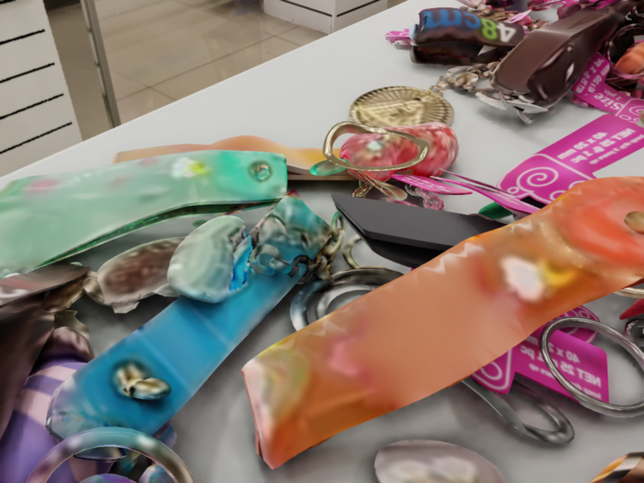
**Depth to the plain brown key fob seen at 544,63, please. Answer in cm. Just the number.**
23.7

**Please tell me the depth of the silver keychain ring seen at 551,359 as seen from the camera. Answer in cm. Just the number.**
13.9

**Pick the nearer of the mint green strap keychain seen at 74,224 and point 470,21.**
mint green strap keychain seen at 74,224

